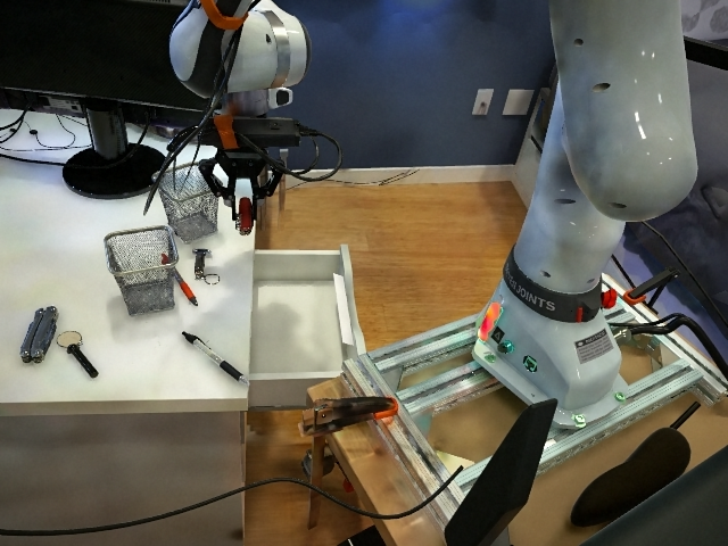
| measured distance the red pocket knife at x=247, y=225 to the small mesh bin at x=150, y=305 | 0.195 m. |
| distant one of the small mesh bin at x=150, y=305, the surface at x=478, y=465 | The small mesh bin at x=150, y=305. |
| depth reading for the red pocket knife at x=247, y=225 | 0.932 m. |
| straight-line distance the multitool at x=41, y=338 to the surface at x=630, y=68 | 0.819 m. |
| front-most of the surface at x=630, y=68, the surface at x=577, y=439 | The surface at x=630, y=68. |
